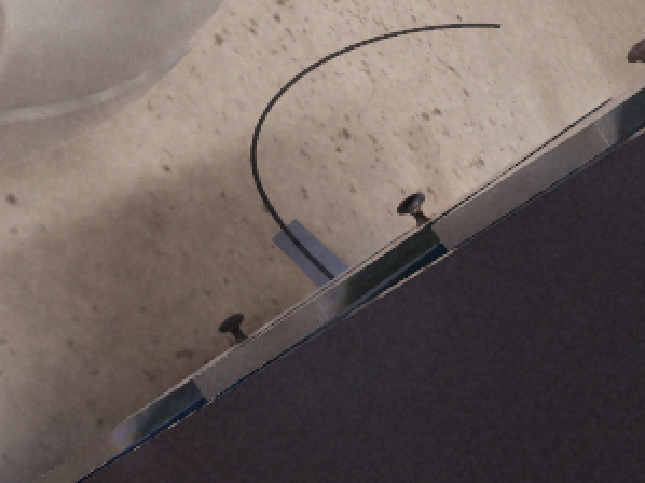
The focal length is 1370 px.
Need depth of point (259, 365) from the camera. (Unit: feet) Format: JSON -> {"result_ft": 3.2}
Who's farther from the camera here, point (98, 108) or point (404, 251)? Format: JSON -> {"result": "point (98, 108)"}
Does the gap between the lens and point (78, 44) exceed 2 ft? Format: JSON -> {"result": true}
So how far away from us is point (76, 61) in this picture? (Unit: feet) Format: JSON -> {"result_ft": 4.1}
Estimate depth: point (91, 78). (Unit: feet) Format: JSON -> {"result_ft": 4.2}
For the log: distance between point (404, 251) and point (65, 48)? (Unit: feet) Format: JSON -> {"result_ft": 1.3}
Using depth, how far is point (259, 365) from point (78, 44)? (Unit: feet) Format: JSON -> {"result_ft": 1.3}
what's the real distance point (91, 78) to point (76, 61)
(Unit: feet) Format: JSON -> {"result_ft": 0.2}
